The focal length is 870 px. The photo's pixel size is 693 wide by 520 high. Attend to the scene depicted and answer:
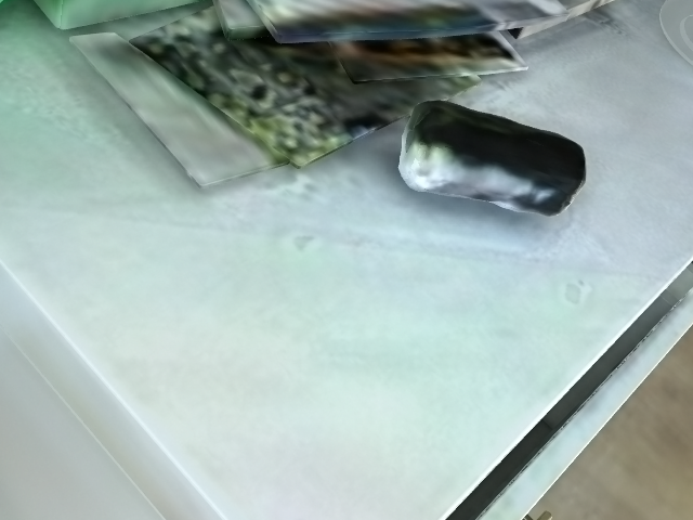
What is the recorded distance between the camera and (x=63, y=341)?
26.5 cm

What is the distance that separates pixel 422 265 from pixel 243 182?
0.073 metres

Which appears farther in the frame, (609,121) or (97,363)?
(609,121)

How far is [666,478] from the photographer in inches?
41.96

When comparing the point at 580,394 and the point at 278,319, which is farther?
the point at 580,394

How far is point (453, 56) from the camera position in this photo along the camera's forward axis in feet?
1.312

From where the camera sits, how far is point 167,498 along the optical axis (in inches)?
10.39

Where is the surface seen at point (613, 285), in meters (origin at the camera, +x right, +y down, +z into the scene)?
(0.106, 0.010, 0.344)

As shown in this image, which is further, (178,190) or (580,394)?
(580,394)

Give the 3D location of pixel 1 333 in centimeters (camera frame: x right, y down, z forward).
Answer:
(-11.6, 2.4, 30.0)

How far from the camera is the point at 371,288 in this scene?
307 millimetres

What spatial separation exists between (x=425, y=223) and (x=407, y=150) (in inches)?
1.15

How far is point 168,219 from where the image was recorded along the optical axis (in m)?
0.300

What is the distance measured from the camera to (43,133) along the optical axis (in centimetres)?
30.7

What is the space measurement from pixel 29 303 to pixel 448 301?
0.140 meters

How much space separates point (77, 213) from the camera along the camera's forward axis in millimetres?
291

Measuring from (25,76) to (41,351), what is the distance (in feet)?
0.347
